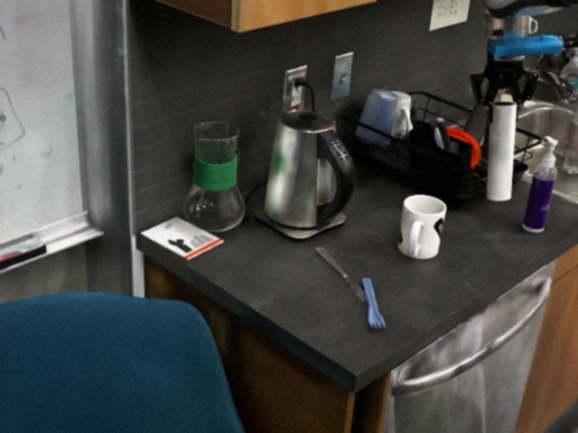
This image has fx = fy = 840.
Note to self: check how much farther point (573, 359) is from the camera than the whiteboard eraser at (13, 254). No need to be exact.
0.6 m
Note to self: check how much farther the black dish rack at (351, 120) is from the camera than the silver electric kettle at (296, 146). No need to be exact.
0.4 m
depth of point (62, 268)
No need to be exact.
1.9 m
